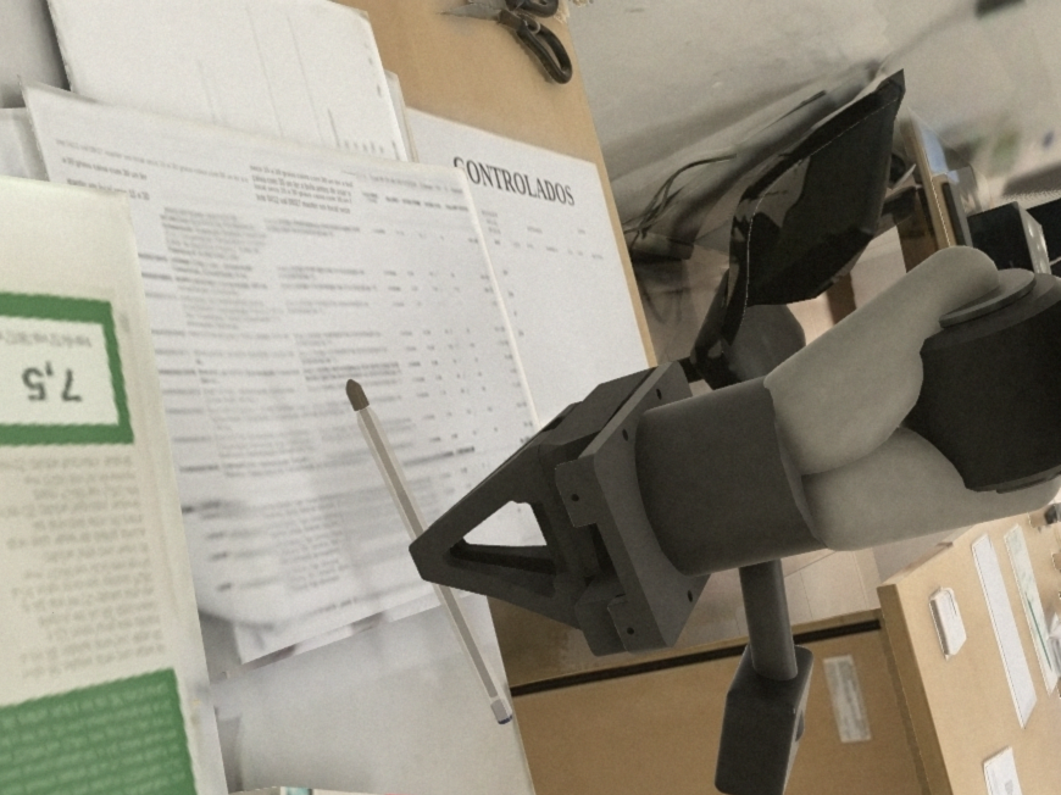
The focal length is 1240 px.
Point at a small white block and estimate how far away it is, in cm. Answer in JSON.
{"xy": [943, 601], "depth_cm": 157.2}
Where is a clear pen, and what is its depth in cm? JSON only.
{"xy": [367, 415], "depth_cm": 44.4}
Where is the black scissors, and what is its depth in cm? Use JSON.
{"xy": [562, 73], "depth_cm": 96.2}
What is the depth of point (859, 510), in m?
0.365
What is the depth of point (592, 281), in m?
0.942
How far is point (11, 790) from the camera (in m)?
0.276
